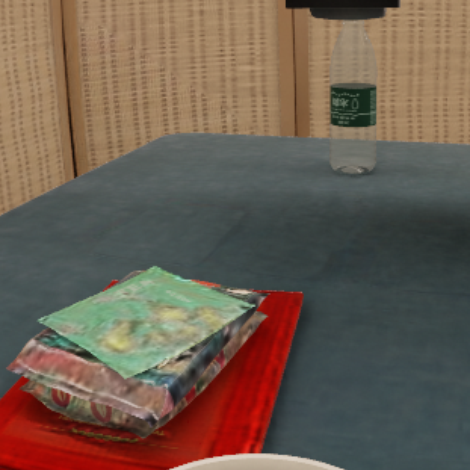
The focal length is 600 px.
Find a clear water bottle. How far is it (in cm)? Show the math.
Location: (345, 145)
Opposite edges: (329, 97), (376, 97)
Apparent size = 376 - 329 = 47 px
Real size ≈ 6.2 cm
Distance from the camera = focal length × real size / apparent size = 600 × 6.2 / 47 = 79.1 cm
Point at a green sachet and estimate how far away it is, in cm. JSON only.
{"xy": [156, 301], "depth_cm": 34.6}
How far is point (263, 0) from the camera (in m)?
1.21
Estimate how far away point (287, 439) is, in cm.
29.5
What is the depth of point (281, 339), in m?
0.38
